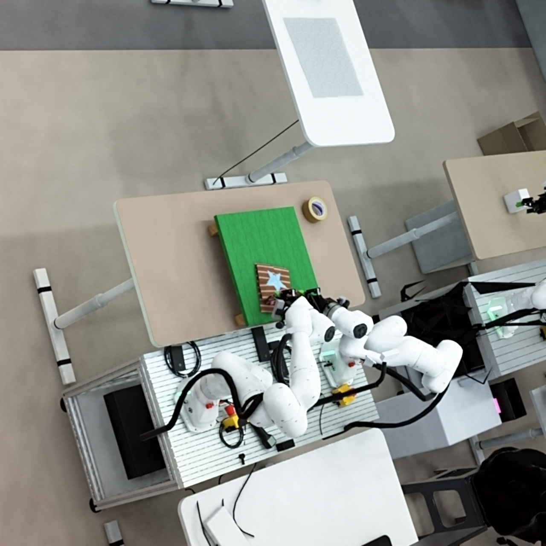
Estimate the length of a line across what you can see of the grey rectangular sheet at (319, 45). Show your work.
Real size ~ 42.2 cm
Opposite edges: (309, 17), (339, 96)
Size in pixels = sqrt((339 - 309)**2 + (96 - 17)**2) = 85 px
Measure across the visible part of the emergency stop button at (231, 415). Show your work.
Real size ~ 10.7 cm
Opposite edges: (226, 405), (238, 428)
Size in pixels = sqrt((238 - 226)**2 + (428 - 405)**2) = 26 px
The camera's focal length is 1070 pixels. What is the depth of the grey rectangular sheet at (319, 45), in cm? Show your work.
Depth = focal length * real size / size in pixels = 1070 * 42.2 / 85 = 531.2 cm
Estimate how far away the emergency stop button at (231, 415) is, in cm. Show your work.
Depth = focal length * real size / size in pixels = 1070 * 10.7 / 26 = 440.3 cm
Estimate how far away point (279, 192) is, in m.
4.752
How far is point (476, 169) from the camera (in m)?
5.780
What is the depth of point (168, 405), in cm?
421.0
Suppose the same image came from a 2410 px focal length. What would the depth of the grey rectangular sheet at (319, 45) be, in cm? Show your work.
Depth = focal length * real size / size in pixels = 2410 * 42.2 / 85 = 1196.5 cm
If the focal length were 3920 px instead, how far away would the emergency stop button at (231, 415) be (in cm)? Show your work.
Depth = focal length * real size / size in pixels = 3920 * 10.7 / 26 = 1613.2 cm
